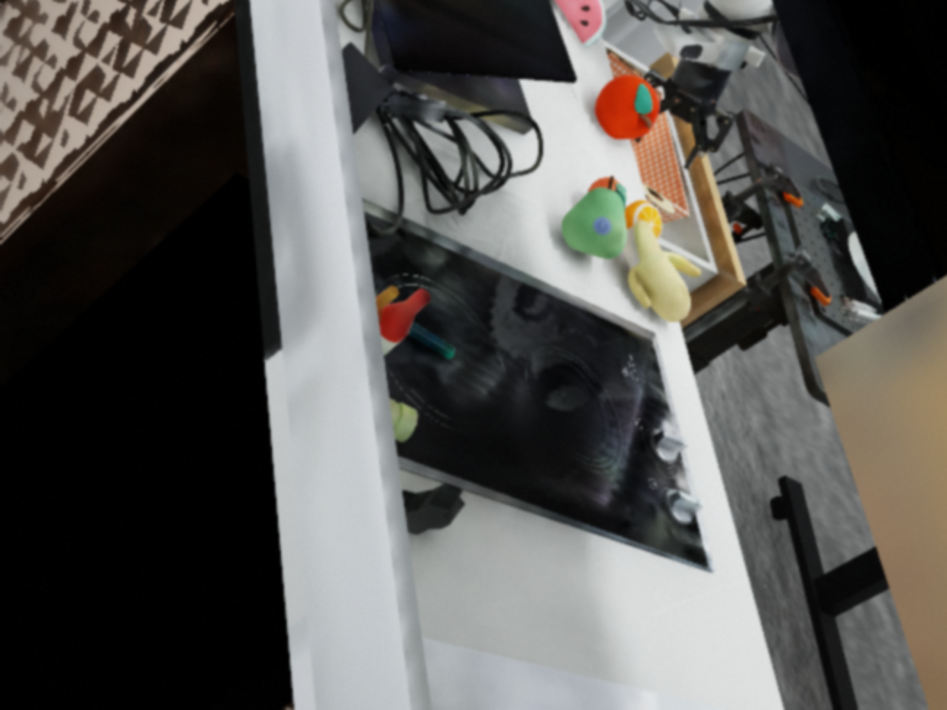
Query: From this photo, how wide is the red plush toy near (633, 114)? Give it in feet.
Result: About 0.3 feet.
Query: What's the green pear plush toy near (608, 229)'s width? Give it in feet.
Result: Best guess: 0.3 feet.
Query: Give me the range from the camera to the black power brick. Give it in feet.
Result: Around 5.5 feet.
